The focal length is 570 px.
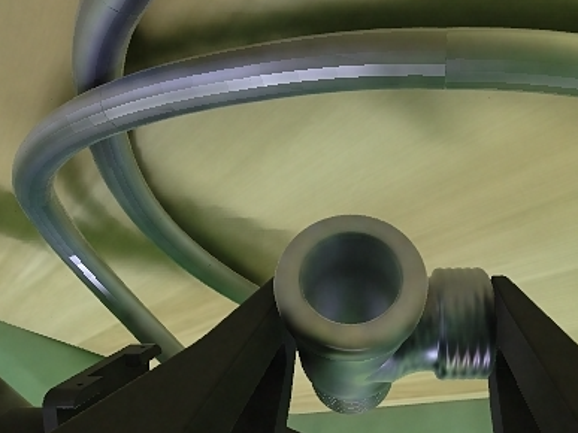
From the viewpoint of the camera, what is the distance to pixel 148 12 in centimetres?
18.1

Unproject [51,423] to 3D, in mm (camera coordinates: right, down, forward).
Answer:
(-87, 77, 226)

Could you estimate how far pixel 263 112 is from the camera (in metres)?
0.207

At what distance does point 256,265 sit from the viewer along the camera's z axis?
0.325 m

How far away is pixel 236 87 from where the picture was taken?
0.155 meters

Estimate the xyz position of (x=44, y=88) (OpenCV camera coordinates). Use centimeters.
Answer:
(-9.0, -4.7, 23.2)

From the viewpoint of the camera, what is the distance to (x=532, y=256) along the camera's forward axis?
23.9 cm

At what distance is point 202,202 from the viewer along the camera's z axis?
27.7cm

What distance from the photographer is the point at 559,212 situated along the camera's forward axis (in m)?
0.208

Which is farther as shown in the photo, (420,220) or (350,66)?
(420,220)

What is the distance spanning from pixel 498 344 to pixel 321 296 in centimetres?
3.4

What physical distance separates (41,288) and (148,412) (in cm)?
43.9

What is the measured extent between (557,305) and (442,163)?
124mm

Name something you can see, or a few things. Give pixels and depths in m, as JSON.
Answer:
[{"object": "silver angle valve fitting", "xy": [360, 342], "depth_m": 0.090}]

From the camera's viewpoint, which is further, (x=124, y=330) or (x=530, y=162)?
(x=124, y=330)

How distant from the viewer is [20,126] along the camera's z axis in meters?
0.261

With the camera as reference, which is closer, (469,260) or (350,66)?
(350,66)

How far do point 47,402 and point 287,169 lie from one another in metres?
0.125
